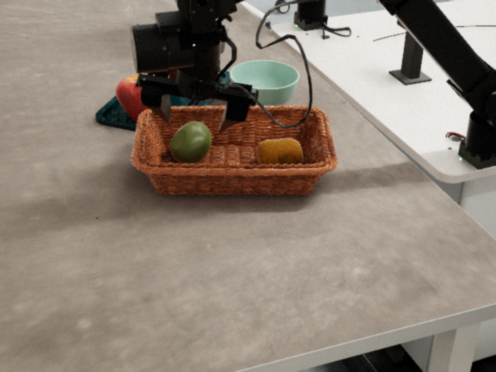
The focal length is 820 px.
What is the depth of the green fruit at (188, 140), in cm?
127.3
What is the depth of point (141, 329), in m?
0.961
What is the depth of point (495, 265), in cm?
108.3
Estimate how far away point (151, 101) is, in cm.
116.0
